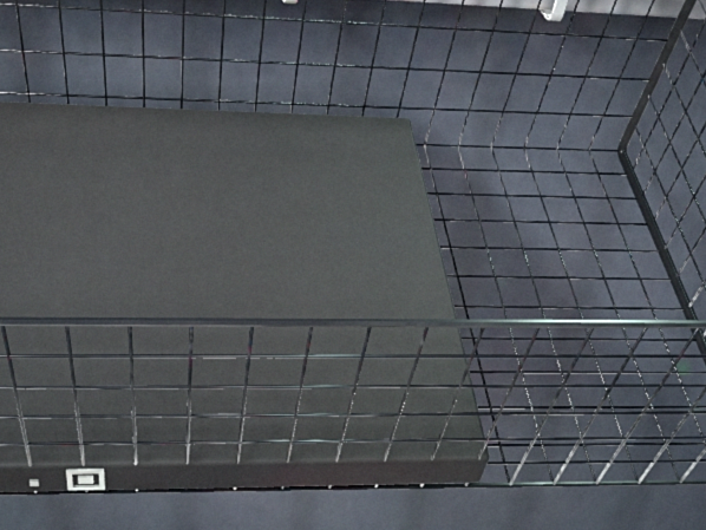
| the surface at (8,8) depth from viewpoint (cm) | 35.8 |
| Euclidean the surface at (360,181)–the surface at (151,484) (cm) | 12.7 |
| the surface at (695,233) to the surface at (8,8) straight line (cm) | 28.9 |
